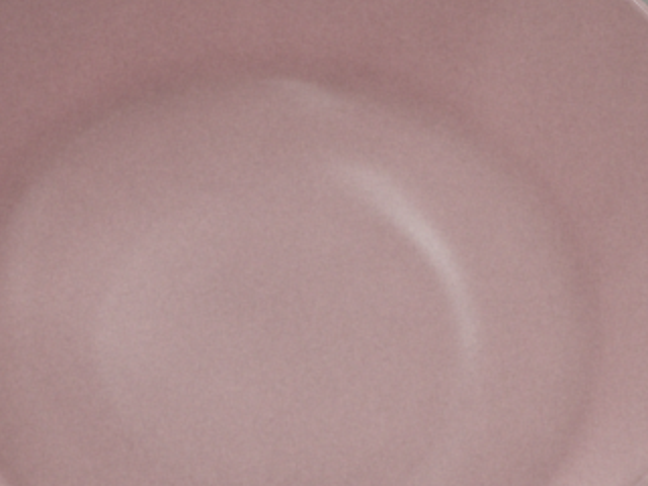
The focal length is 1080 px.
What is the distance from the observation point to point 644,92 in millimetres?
161

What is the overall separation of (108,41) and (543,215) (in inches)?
3.04

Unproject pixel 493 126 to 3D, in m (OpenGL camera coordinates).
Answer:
(0.028, 0.019, -0.186)

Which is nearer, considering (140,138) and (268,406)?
(268,406)

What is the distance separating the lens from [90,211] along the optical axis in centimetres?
18.3

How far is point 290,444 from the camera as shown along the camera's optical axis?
165mm

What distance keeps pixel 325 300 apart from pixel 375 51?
0.044m

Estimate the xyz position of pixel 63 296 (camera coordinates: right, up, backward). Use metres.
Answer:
(-0.043, -0.009, -0.175)

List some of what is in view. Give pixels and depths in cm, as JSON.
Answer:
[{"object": "pink bowl", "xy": [509, 308], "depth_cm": 17.8}]

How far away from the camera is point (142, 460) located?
161mm

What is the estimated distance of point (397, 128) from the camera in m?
0.194

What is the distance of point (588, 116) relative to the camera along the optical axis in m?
0.171

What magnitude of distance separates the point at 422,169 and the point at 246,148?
0.031m

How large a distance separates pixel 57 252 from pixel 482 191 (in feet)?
0.238

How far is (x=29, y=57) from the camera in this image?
0.171 metres

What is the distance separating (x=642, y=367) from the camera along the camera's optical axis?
5.82 inches
